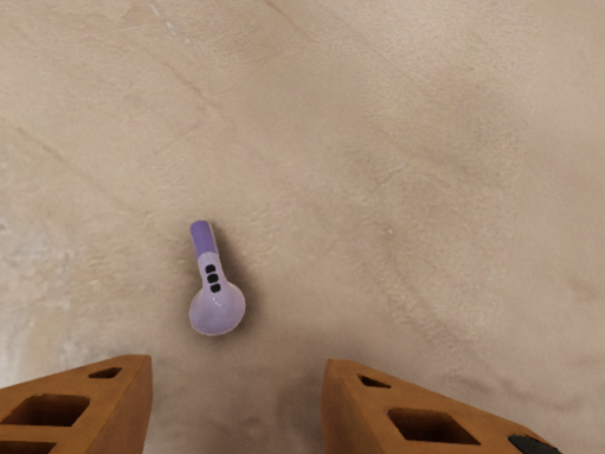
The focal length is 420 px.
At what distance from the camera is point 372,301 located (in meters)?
0.138

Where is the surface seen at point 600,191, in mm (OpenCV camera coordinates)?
(98, -13, 157)

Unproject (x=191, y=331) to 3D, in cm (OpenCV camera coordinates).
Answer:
(-3.4, 3.1, 12.7)

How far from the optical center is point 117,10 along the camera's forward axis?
139 millimetres

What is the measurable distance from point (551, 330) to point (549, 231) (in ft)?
0.101

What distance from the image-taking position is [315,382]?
131 mm

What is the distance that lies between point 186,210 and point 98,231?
28 millimetres

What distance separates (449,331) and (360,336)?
27mm

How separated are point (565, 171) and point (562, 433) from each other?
81 millimetres

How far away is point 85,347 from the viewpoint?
0.121 metres

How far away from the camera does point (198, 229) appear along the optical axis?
0.409 feet

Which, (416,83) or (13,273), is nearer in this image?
(13,273)

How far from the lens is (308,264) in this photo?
0.136 metres

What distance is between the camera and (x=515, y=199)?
0.497ft

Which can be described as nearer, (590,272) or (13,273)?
(13,273)

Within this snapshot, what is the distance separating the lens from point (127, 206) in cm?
12.9
